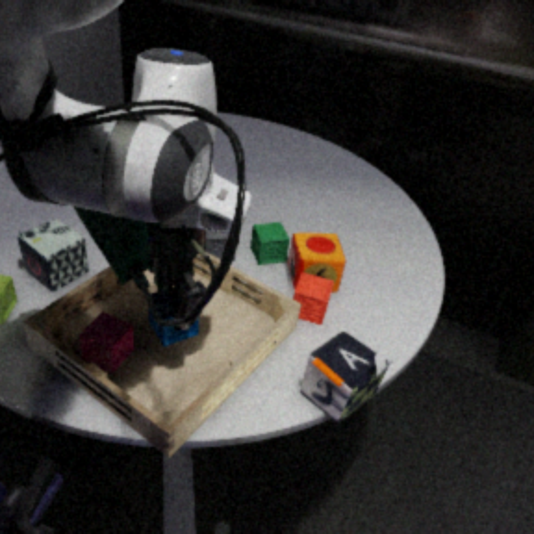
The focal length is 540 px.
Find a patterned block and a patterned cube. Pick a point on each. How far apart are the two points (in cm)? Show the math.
Patterned block: at (310, 253), depth ≈ 88.8 cm
Patterned cube: at (52, 241), depth ≈ 86.9 cm
Difference across the image ≈ 41.8 cm
Depth difference = 88.8 − 86.9 = 1.9 cm
Straight-line distance = √(difference across the image² + depth difference²) = √(41.8² + 1.9²) = 41.8 cm
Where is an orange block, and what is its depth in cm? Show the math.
Location: (314, 295)
Edge pixels: (305, 320), (317, 276)
Size in pixels = √((317 − 305)² + (320 − 276)²) = 46 px
True size ≈ 7.5 cm
Depth = focal length × true size / size in pixels = 540 × 7.5 / 46 = 88.0 cm
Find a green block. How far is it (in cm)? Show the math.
Location: (267, 245)
Edge pixels: (269, 222), (269, 262)
Size in pixels = 262 − 222 = 40 px
True size ≈ 7.4 cm
Depth = focal length × true size / size in pixels = 540 × 7.4 / 40 = 99.9 cm
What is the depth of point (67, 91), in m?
1.507
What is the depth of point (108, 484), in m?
1.410
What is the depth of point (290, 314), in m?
0.811
